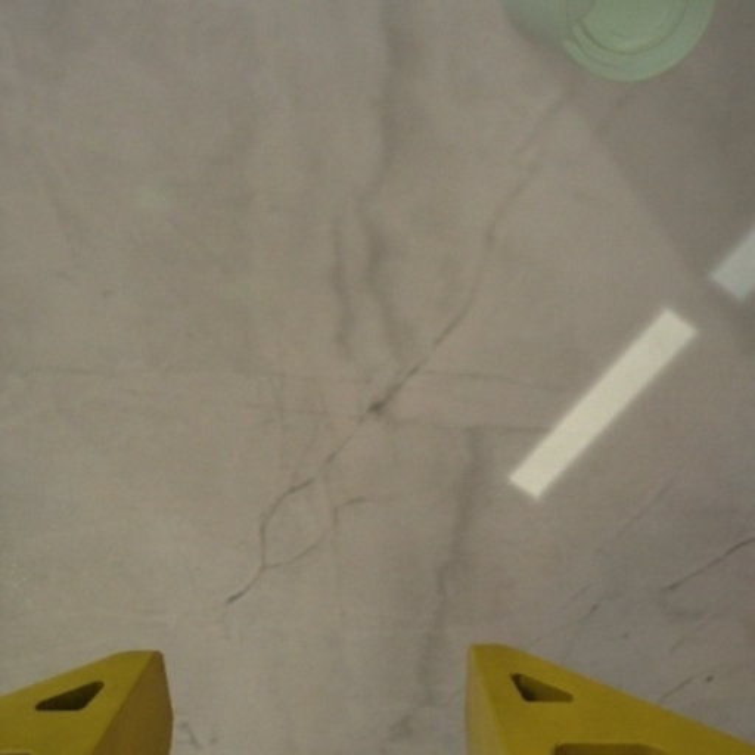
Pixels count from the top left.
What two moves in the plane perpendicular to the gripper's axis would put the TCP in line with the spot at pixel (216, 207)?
Shift 18mm left and 41mm up.

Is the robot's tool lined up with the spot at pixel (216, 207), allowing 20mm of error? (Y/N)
N.

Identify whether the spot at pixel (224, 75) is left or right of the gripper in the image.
Pretty sure it's left.

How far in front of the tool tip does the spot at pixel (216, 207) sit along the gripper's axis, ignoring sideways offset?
Around 54mm to go.

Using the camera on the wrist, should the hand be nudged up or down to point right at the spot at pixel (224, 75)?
Looks like up.

